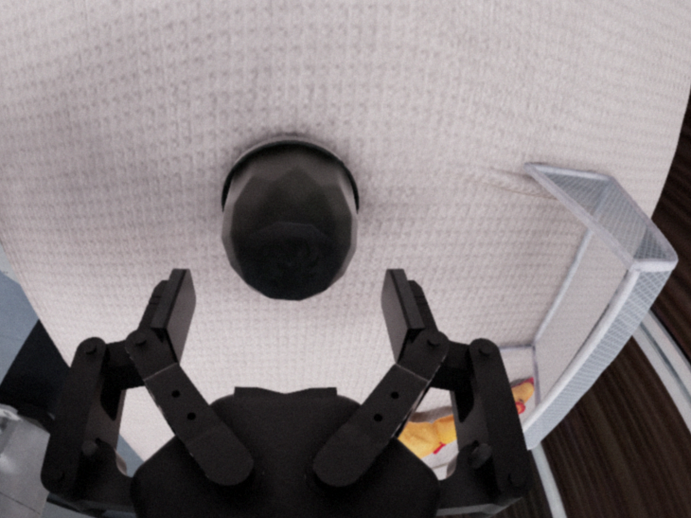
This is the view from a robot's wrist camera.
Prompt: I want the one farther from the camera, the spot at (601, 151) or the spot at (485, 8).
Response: the spot at (601, 151)

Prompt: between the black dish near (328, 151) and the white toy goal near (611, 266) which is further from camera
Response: the white toy goal

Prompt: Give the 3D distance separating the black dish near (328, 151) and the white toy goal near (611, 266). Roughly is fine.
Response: 23 centimeters

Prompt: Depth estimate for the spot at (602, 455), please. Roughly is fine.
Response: 57 centimeters

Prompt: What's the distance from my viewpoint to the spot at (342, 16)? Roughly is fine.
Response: 16 centimeters

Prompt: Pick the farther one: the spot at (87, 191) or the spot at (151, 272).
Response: the spot at (151, 272)

